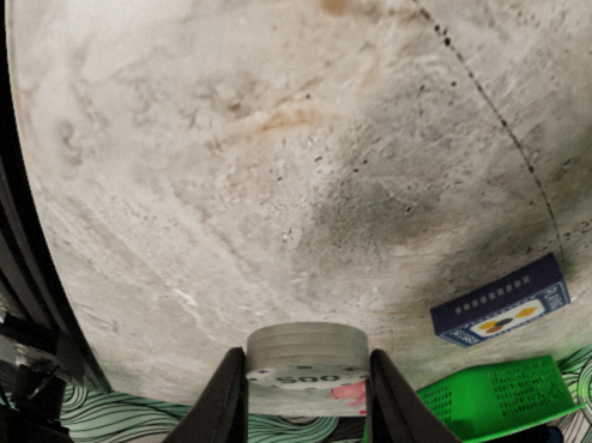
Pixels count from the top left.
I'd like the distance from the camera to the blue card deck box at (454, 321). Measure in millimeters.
209 mm.

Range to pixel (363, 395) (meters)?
0.338 m.

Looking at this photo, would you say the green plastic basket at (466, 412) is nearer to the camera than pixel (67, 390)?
Yep.

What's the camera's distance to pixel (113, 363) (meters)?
0.365 m.

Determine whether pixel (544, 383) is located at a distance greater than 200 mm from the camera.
Yep.

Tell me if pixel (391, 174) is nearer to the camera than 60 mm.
Nope.

